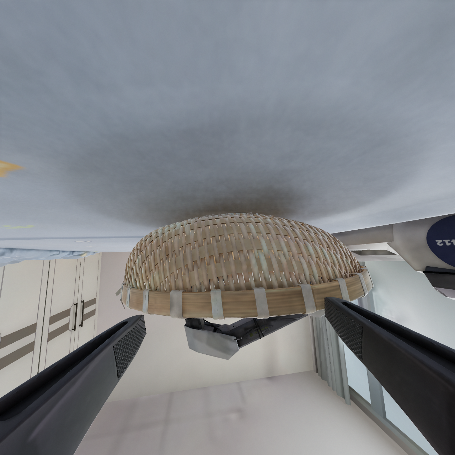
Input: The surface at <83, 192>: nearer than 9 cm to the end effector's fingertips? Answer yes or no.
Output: No
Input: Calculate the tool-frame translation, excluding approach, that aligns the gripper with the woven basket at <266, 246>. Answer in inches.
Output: The alignment correction needed for the woven basket at <266, 246> in the gripper frame is 0.9 in to the right and 1.2 in up.
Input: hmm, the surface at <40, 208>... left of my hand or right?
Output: The surface at <40, 208> is positioned to the gripper's left.
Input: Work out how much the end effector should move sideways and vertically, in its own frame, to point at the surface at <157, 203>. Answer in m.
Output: The sideways and vertical offset from the gripper's axis to the surface at <157, 203> is 0.066 m to the left and 0.062 m up.
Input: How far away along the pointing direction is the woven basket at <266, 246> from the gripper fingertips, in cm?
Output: The approach depth from the fingertips to the woven basket at <266, 246> is about 3.0 cm.
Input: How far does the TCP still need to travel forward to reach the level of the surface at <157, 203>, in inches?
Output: The surface at <157, 203> lies ahead of the gripper tips, along the gripper axis, by 2.8 in.
